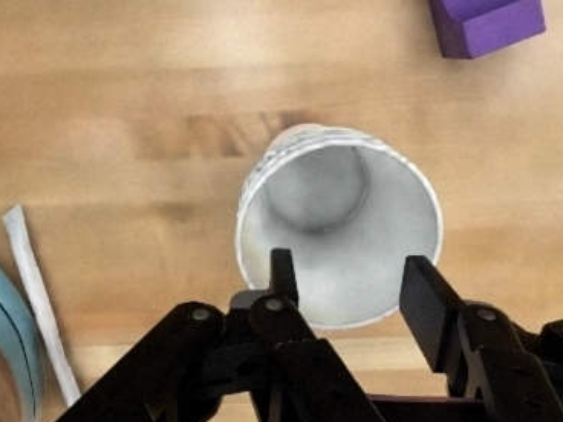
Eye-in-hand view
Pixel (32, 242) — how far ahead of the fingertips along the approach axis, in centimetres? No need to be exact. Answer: 13 cm
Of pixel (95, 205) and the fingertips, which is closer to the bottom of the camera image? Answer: the fingertips
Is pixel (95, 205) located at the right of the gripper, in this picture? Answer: no
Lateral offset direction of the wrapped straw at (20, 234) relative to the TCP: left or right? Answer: left
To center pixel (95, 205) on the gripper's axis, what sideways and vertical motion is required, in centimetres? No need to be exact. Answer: left 13 cm and down 2 cm
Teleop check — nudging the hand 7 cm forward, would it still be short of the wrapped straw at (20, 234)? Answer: yes
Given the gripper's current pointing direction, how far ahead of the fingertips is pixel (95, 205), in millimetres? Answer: 132 mm
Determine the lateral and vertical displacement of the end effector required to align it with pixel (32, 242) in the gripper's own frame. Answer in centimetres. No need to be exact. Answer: left 18 cm and down 4 cm
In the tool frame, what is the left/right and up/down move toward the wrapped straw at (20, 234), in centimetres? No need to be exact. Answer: left 18 cm and down 4 cm
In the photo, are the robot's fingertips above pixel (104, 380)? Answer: yes
